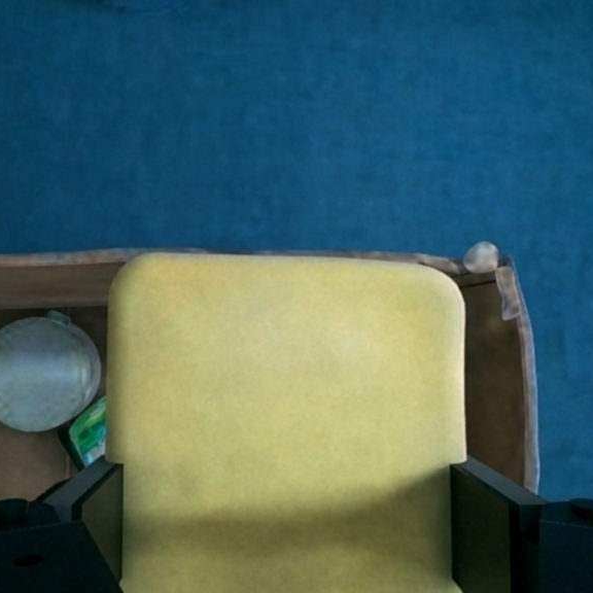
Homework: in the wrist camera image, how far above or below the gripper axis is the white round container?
up 26 mm
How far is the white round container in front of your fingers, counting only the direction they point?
149 mm
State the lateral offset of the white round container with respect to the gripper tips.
left 119 mm
